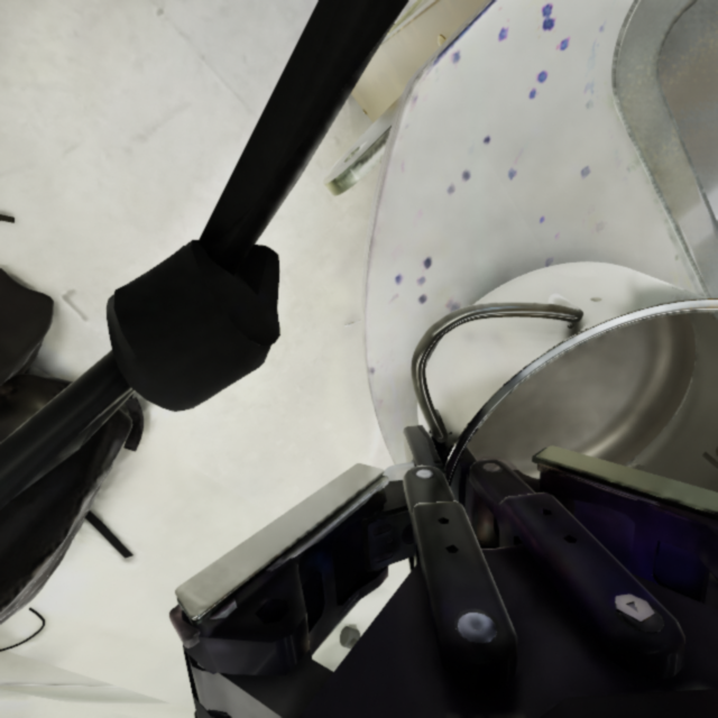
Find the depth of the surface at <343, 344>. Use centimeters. 82.3
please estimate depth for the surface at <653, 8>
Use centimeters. 13.0
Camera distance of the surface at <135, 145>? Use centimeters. 62.0
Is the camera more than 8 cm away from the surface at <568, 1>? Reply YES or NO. YES
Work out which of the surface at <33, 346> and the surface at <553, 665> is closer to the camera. surface at <553, 665>
